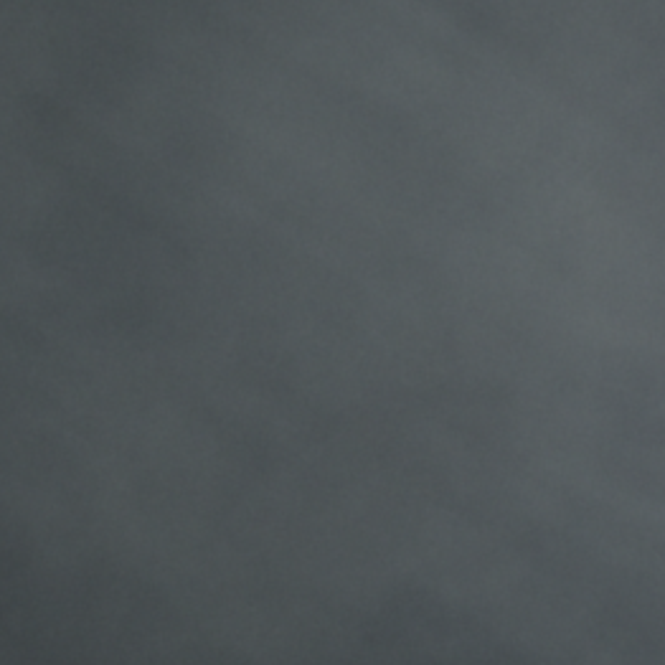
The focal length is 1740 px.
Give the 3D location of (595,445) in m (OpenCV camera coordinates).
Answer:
(0.016, 0.007, 0.107)

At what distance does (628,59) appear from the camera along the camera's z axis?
0.110 meters

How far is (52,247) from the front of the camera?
10.8 centimetres

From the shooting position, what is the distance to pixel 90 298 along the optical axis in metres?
0.108

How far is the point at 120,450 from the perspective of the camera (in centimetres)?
10.7

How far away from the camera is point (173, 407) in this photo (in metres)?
0.107

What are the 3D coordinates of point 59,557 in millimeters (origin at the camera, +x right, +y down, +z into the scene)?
(-16, 13, 106)

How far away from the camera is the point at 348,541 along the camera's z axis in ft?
0.349

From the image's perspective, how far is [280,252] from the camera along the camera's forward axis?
0.108m

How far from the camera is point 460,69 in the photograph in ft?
0.361

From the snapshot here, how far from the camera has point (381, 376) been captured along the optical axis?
0.108 metres

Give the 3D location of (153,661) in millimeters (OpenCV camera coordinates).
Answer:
(-11, 19, 105)
